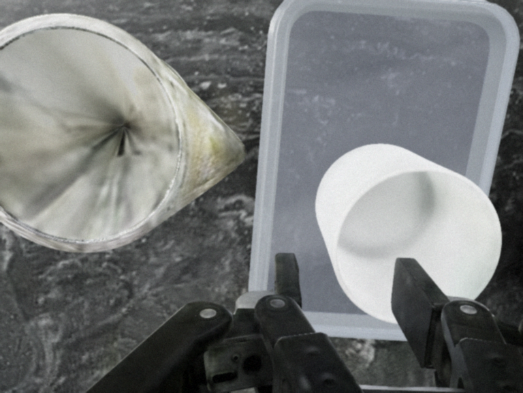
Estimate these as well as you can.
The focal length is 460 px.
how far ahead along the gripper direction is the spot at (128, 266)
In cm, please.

13 cm

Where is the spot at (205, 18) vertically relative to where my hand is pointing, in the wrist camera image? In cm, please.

10 cm up

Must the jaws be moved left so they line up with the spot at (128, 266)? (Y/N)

Y

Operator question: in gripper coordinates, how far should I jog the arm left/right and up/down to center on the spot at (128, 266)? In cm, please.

12 cm left, then 6 cm down

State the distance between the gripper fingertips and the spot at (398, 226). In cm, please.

14 cm

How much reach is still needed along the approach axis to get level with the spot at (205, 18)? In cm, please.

14 cm

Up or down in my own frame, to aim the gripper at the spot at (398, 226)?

down

